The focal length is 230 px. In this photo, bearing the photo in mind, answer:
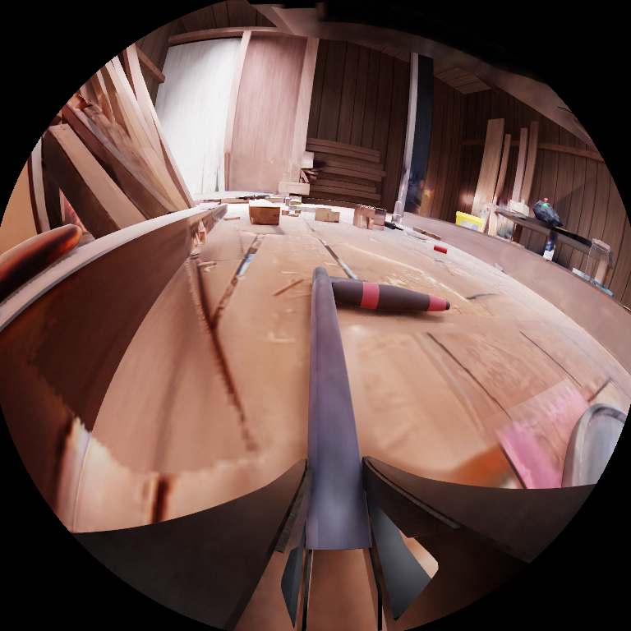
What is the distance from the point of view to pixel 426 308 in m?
0.225

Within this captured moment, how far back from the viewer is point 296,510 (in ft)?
0.090

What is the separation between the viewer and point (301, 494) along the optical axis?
0.116 ft

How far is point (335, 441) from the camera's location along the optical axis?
0.227 ft

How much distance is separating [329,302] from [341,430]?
0.113 m

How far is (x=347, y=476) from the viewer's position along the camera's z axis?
0.057 metres

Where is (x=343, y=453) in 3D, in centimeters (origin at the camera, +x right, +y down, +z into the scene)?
(0.9, 4.6, 6.5)

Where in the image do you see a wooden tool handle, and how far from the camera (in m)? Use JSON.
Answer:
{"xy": [72, 236], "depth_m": 0.109}

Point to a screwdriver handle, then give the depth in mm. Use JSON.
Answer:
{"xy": [354, 296], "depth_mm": 221}

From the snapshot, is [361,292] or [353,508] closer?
[353,508]

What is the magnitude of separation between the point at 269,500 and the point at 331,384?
2.58 inches

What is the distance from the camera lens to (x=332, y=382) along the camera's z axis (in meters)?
0.096

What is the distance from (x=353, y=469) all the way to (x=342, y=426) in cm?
1.8

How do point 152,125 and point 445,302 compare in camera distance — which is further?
point 152,125

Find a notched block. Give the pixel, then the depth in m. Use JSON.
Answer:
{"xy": [368, 214], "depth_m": 0.774}

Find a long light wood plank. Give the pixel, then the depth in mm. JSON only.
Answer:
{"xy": [260, 209], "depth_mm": 634}

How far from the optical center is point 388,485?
3.9cm

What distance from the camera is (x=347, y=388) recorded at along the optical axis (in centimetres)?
9.7

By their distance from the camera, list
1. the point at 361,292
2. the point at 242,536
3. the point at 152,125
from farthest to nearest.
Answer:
the point at 152,125, the point at 361,292, the point at 242,536

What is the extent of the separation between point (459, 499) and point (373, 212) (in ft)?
2.883

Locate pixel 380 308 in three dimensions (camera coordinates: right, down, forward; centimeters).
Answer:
(6.8, -0.7, 22.7)
